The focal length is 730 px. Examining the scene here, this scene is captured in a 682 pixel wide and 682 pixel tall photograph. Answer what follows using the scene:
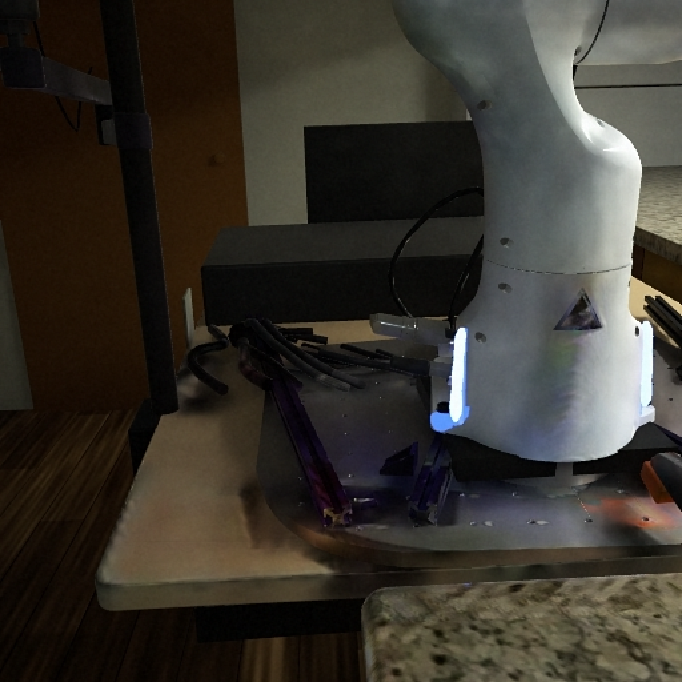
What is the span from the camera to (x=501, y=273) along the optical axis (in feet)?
1.769

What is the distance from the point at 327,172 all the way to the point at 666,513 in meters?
0.844

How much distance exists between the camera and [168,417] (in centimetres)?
72.7

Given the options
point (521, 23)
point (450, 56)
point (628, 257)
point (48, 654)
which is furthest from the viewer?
point (48, 654)

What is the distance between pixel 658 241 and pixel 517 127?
918 mm

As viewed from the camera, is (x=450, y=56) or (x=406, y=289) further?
(x=406, y=289)

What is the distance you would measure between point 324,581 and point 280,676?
3.977 feet

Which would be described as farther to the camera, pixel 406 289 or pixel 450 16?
pixel 406 289

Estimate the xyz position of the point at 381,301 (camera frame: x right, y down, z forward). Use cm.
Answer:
(5.6, -5.4, 100.7)

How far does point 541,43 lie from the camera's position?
0.459m

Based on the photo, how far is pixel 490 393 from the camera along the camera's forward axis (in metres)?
0.561

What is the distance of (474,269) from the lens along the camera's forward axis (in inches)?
39.39

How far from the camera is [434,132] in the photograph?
1200 millimetres

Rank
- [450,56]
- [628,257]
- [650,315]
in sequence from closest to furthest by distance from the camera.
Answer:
[450,56] → [628,257] → [650,315]

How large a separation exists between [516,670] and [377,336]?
635mm

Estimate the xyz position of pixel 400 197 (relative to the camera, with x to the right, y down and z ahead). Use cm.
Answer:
(10.2, -24.6, 125.7)

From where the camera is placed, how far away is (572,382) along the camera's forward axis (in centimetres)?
53.5

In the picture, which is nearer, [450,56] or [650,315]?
[450,56]

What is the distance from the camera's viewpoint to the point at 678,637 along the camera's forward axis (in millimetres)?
351

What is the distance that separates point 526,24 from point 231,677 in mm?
1477

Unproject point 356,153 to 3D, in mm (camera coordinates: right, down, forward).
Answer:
(25, -310, 1211)

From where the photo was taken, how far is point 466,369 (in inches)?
22.48

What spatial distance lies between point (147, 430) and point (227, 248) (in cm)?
44.1
